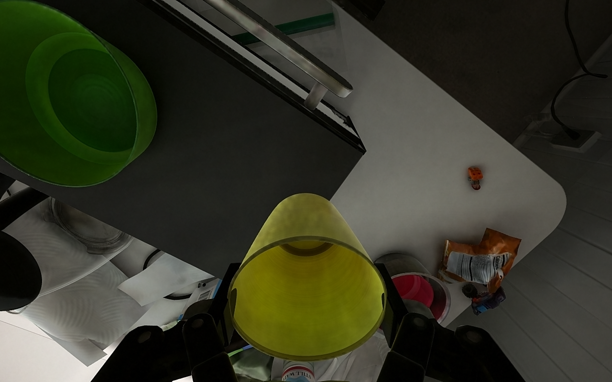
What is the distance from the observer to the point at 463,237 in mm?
491

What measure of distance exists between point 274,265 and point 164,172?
5.53 inches

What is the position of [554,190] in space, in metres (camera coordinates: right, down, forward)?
(0.463, -0.001, 0.459)

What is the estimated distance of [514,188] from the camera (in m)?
0.46

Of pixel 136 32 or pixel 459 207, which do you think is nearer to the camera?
pixel 136 32

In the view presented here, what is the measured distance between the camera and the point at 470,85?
108.6cm

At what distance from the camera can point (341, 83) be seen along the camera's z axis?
0.20m

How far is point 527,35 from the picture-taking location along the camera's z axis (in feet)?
3.36

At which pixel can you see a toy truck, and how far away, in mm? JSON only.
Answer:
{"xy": [480, 304], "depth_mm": 498}

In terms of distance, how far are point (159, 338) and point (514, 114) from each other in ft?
4.93

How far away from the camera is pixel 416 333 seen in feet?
0.32

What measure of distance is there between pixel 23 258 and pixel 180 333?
33.3cm

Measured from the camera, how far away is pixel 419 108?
40.8 cm

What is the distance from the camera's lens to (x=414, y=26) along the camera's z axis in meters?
1.01

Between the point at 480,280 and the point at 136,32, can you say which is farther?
the point at 480,280

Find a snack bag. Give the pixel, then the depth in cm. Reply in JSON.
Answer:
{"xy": [465, 258], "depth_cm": 46.5}

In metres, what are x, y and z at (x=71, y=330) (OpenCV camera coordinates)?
(-0.394, 0.235, 0.415)

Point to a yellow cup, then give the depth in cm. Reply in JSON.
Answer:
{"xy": [303, 261], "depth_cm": 19.8}

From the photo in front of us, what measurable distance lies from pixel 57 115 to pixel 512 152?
2.031 feet

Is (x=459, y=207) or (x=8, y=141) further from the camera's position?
(x=459, y=207)
